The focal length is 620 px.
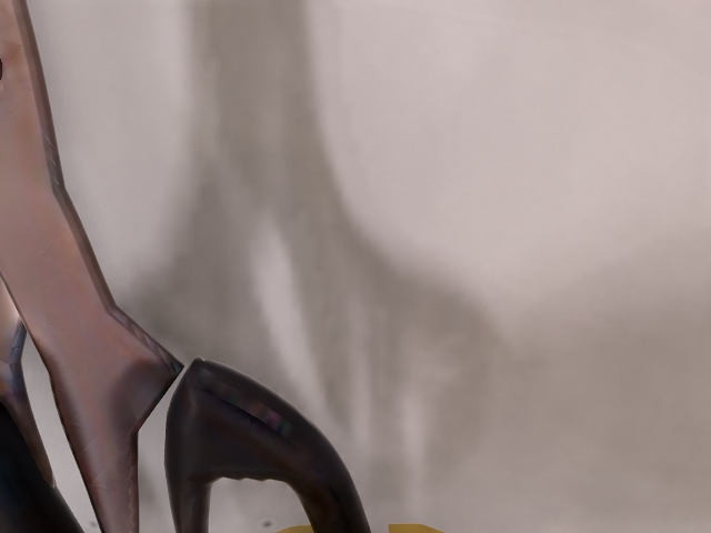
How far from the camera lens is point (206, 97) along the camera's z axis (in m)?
0.093

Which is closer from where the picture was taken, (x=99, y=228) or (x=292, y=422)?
(x=292, y=422)

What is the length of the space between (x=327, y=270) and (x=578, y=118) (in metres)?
0.046

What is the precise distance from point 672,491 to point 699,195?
6.1cm

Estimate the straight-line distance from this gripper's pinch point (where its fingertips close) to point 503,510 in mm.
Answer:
44

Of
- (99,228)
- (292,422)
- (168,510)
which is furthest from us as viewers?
(168,510)

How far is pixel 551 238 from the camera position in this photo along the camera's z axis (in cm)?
10.2

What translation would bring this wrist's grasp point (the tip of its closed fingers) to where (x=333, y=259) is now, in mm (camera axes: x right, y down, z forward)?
(-4, -44, 11)

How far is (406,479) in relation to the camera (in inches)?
4.72

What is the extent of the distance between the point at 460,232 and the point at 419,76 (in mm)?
26

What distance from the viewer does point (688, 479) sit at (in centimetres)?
12.2

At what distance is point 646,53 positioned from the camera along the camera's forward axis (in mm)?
92

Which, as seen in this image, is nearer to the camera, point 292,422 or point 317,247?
point 292,422

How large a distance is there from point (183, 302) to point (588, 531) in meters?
0.093

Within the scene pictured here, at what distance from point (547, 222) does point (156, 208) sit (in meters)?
0.063

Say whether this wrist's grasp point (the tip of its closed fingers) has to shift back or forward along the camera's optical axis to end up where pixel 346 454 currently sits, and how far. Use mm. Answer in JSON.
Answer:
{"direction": "forward", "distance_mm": 26}

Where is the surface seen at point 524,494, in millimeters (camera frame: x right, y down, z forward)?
(33, 45, 122)

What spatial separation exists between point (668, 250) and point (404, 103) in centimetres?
5.1

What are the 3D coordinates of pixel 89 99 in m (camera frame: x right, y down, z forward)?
(-0.040, -0.025, 0.092)

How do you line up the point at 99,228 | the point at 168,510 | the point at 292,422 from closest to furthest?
the point at 292,422 → the point at 99,228 → the point at 168,510

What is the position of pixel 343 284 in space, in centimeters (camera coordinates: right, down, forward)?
(-0.2, 0.3, 10.5)

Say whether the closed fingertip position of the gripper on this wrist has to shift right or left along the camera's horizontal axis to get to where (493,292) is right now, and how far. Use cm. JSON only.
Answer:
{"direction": "right", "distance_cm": 2.3}

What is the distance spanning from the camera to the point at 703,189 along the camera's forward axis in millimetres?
100

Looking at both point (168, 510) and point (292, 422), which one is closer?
point (292, 422)

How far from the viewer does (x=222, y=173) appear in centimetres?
9.7

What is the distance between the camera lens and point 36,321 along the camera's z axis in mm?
71

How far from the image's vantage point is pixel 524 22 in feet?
0.296
